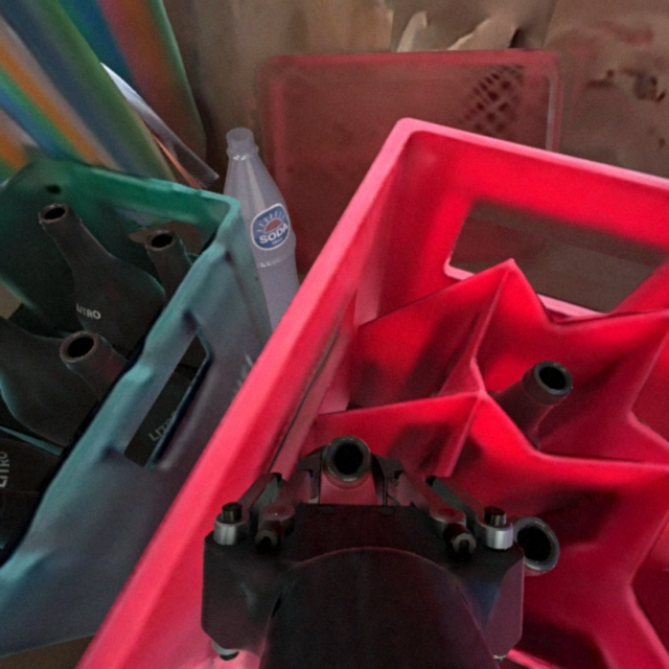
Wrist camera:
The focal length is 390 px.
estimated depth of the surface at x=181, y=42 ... 54.7 cm
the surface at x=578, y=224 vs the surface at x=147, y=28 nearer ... the surface at x=578, y=224
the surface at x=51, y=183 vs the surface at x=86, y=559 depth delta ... 12.1 cm
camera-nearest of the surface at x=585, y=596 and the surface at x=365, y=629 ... the surface at x=365, y=629
